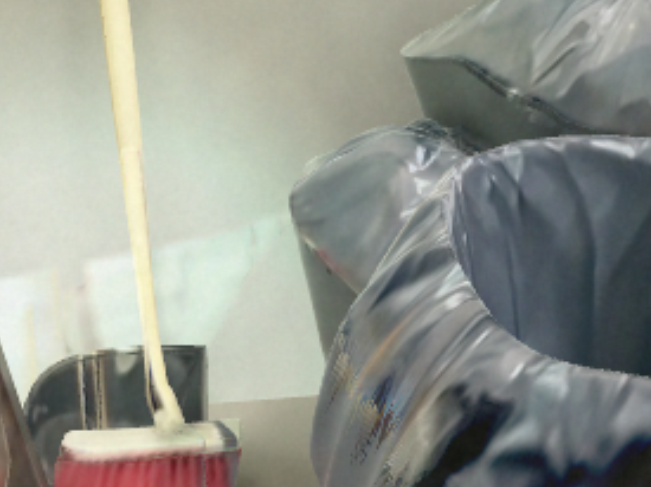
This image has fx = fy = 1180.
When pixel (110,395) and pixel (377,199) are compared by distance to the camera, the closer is pixel (377,199).
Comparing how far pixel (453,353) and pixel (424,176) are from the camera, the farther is pixel (424,176).
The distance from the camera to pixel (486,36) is 43 inches.
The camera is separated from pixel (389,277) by 30 inches.
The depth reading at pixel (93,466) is 53 inches.
